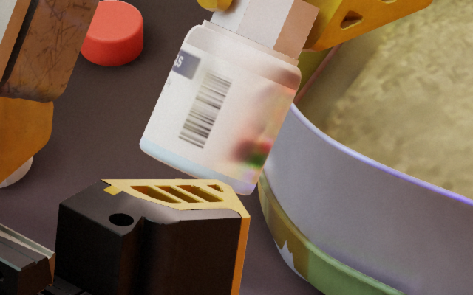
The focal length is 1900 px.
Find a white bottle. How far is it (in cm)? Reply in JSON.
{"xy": [220, 122], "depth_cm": 53.3}
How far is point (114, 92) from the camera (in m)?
0.79
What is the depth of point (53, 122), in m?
0.78
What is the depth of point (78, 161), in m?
0.76
